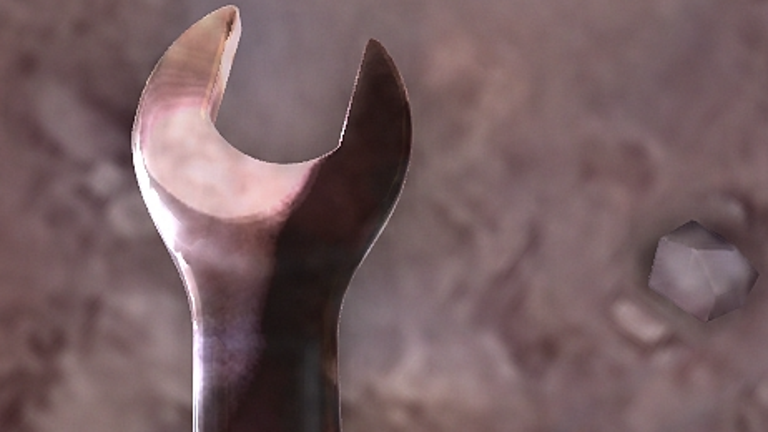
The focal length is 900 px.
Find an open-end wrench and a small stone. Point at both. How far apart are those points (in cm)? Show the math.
Open-end wrench: pixel (280, 225), depth: about 9.3 cm
Small stone: pixel (702, 273), depth: about 12.0 cm
Gap across the image: about 5.6 cm
Depth gap = 12.0 - 9.3 = 2.7 cm
Total distance = sqrt(gap across the image^2 + depth gap^2) = sqrt(5.6^2 + 2.7^2) = 6.2 cm
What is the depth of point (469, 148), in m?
0.126
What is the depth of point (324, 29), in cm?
12.5
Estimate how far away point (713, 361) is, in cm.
12.5
